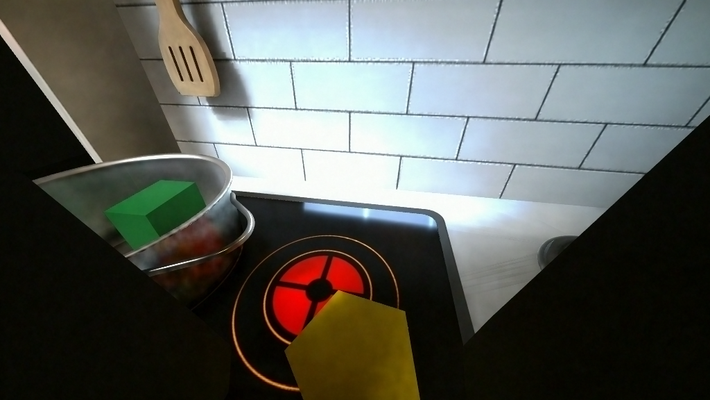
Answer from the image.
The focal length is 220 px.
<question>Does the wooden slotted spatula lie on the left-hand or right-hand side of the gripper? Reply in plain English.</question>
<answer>Compared with the jaws, the wooden slotted spatula is off to the left.</answer>
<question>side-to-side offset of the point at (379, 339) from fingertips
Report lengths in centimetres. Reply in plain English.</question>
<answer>For the fingers to line up with the point at (379, 339), the hand should shift 1.0 centimetres right.</answer>
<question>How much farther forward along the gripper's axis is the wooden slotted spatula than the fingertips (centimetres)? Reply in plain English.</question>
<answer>Along where the gripper points, the separation between its tips and the wooden slotted spatula is 9.6 centimetres.</answer>
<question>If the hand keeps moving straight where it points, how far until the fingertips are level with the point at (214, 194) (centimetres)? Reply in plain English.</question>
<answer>In the pointing direction, the distance still to close between the jaws and the point at (214, 194) is 10.7 centimetres.</answer>
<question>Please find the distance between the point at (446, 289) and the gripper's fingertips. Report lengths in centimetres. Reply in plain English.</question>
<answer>The point at (446, 289) is located 8.9 centimetres from the end effector's fingertips.</answer>
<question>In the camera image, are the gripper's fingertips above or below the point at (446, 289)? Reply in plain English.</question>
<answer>The gripper's fingertips appear below the point at (446, 289) in the camera image.</answer>
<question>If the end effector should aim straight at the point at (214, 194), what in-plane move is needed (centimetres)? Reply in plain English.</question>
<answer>Depth aside, aligning with the point at (214, 194) needs a move of 10.9 centimetres left and 6.3 centimetres up.</answer>
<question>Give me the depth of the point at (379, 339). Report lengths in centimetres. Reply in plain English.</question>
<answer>The z-distance from the camera to the point at (379, 339) is 6.8 centimetres.</answer>
